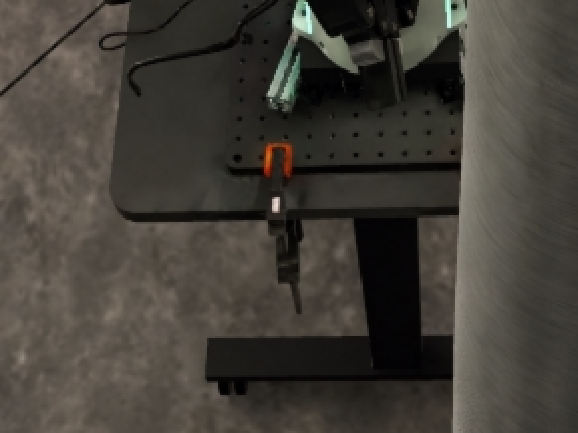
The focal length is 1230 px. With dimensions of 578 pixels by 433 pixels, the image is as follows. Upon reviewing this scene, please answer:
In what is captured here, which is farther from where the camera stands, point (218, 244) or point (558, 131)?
point (218, 244)

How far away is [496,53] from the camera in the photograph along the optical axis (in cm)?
47.3

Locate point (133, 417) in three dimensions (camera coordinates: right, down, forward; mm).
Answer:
(-260, 338, 2066)

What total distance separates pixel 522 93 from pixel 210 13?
1004 mm

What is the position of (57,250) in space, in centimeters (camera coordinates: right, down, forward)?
(-41.9, 6.2, 224.5)

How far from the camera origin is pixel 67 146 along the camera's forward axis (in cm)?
235.7

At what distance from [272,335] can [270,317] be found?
0.114 ft

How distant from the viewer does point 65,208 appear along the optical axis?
7.506 ft

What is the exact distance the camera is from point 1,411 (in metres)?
2.100

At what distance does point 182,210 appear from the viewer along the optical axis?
131.6 cm

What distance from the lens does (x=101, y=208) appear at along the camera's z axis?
2.279 meters

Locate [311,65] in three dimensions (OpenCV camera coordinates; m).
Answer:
(0.024, -0.160, 1.313)

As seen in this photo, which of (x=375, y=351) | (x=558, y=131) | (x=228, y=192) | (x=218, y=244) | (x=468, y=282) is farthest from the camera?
(x=218, y=244)

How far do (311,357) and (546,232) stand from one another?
1469 millimetres

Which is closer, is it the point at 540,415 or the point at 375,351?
the point at 540,415

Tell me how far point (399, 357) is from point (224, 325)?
0.360 meters

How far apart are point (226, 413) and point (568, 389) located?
1.444 metres

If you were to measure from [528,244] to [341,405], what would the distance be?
59.42 inches

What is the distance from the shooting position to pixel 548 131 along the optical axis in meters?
0.475

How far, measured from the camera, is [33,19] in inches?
99.26

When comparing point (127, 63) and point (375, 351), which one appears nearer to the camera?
point (127, 63)

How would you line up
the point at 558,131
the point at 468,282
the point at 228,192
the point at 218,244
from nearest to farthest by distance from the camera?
1. the point at 558,131
2. the point at 468,282
3. the point at 228,192
4. the point at 218,244

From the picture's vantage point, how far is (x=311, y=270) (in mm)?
2164
